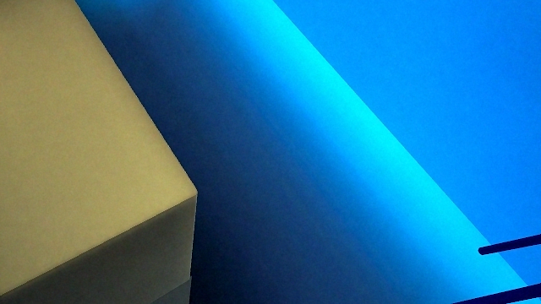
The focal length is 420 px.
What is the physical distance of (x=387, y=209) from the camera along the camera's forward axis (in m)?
1.159

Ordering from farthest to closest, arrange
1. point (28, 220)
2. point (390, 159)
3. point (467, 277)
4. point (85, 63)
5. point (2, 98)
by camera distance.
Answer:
point (390, 159), point (467, 277), point (85, 63), point (2, 98), point (28, 220)

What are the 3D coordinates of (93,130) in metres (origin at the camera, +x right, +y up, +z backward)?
(-0.171, 0.021, -0.408)

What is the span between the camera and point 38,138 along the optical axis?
1.290 ft

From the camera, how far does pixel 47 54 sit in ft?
1.457

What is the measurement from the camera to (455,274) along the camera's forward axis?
3.600 ft

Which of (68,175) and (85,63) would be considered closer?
(68,175)

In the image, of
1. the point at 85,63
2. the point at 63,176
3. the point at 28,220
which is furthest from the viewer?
the point at 85,63

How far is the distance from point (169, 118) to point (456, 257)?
2.835ft

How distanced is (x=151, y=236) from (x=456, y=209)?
1022mm

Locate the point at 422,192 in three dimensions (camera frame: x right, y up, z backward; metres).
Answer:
(0.434, -0.117, -1.209)

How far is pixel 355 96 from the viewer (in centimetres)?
135.3

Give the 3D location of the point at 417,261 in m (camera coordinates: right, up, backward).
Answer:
(0.380, -0.284, -1.096)

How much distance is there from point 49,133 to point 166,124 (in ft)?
2.548

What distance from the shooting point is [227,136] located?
1.186m

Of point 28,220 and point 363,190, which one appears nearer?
point 28,220

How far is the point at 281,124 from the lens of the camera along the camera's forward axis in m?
1.241

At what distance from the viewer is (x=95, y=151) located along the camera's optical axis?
1.303ft

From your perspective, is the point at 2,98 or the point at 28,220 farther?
the point at 2,98

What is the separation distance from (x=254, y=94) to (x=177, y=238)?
86.5 cm

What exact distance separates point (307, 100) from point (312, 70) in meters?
0.131

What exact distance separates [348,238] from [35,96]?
0.851 m

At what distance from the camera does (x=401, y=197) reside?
1188mm
